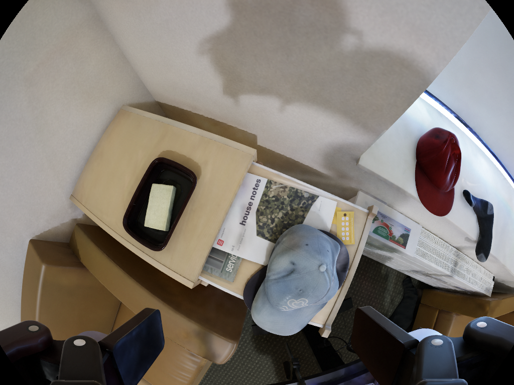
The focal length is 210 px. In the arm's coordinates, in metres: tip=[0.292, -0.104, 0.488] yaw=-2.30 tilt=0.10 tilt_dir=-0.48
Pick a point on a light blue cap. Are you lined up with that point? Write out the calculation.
Light blue cap: at (303, 286)
Where the gripper would land: (261, 257)
Offset right in the picture: about 0.088 m
Offset up in the picture: about -0.057 m
Picture right, in the arm's axes = (cos(yaw), sin(yaw)) = (cos(-2.30), sin(-2.30)) = (-0.666, -0.746)
Picture up, in the arm's axes = (-sin(yaw), cos(yaw)) = (0.746, -0.666)
Move = offset right * picture right + offset up * picture up = 0.088 * (-0.666, -0.746) + (-0.057) * (0.746, -0.666) = (-0.101, -0.028) m
Goal = tip + move = (0.292, -0.104) + (-0.101, -0.028) = (0.191, -0.132) m
Distance to move = sqrt((-0.101)^2 + (-0.028)^2) = 0.105 m
Lined up (within 0.02 m)? 0.105 >= 0.02, so no
